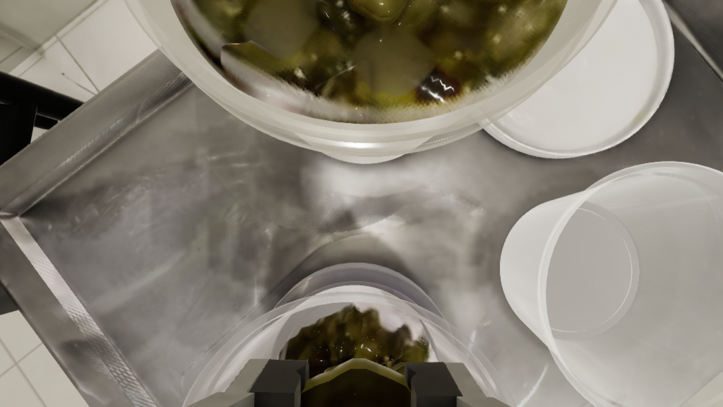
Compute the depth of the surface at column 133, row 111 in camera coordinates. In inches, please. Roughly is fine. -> around 10 inches
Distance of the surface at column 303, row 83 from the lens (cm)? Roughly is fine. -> around 13 centimeters
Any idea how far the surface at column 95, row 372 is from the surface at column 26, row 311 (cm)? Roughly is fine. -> around 8 centimeters
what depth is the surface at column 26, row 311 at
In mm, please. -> around 258 millimeters
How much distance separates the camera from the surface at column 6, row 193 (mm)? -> around 262 millimeters
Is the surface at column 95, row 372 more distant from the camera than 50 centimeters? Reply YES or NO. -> NO
